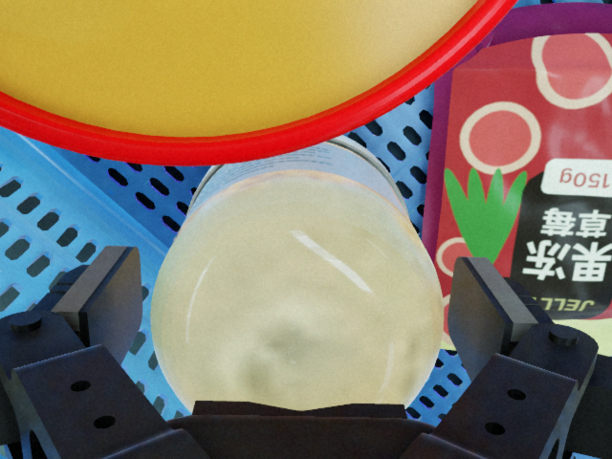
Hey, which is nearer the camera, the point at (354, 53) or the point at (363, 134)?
The point at (354, 53).
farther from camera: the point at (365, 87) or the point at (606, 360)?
The point at (606, 360).
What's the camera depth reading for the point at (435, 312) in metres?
Around 0.128 meters.
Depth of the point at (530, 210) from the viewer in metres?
Around 0.183 meters.
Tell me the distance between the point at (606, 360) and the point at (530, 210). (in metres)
Around 0.081 meters.
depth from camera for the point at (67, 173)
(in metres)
Around 0.206 meters.
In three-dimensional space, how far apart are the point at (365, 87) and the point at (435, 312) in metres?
Around 0.059 meters.
